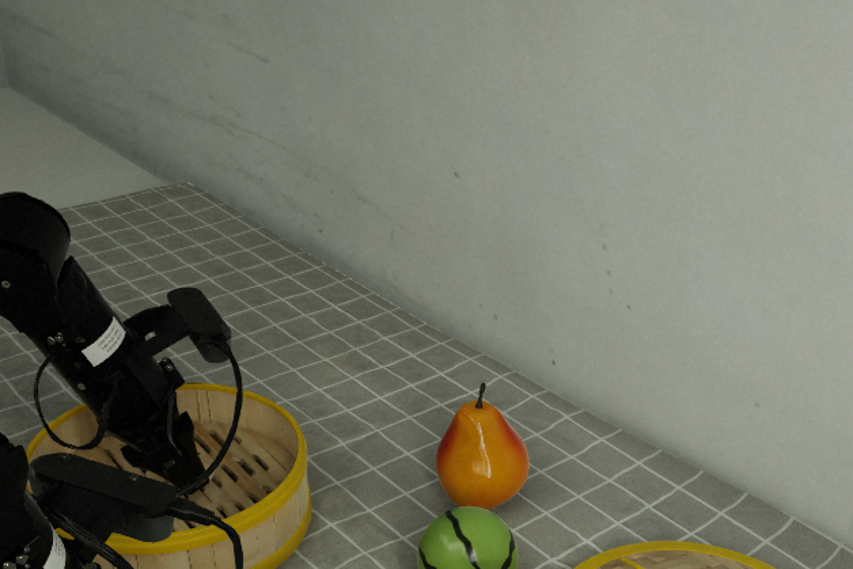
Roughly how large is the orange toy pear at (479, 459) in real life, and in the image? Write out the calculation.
Real size: about 8.2 cm
Edges: (452, 419), (507, 500)
Size in the image = sqrt((507 - 452)^2 + (500 - 419)^2) = 98 px
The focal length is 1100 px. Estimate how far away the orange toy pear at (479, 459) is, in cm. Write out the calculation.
Distance = focal length * real size / size in the image = 1100 * 8.2 / 98 = 92.0 cm
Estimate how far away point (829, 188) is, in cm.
79.1
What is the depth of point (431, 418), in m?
1.045
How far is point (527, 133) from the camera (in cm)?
100.4
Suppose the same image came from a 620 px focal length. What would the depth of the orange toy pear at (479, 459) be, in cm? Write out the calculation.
Distance = focal length * real size / size in the image = 620 * 8.2 / 98 = 51.9 cm
